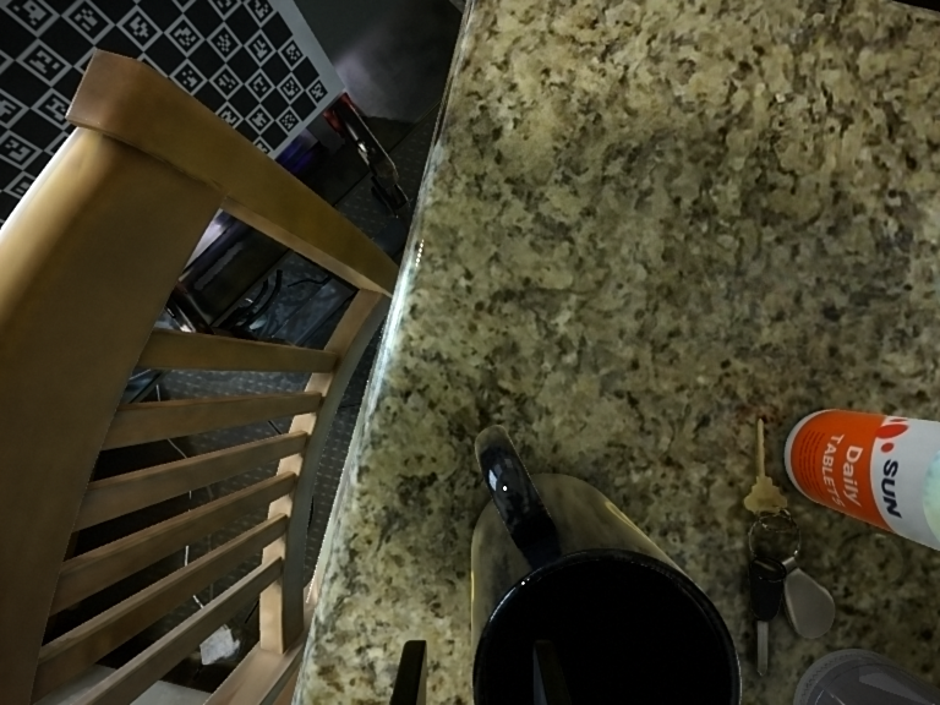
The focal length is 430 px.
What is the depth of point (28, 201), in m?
0.17
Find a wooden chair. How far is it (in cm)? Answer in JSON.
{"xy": [82, 267], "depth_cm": 18.1}
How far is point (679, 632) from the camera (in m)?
0.16
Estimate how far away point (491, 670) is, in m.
0.16
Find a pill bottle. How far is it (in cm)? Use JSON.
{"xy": [896, 464], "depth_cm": 17.0}
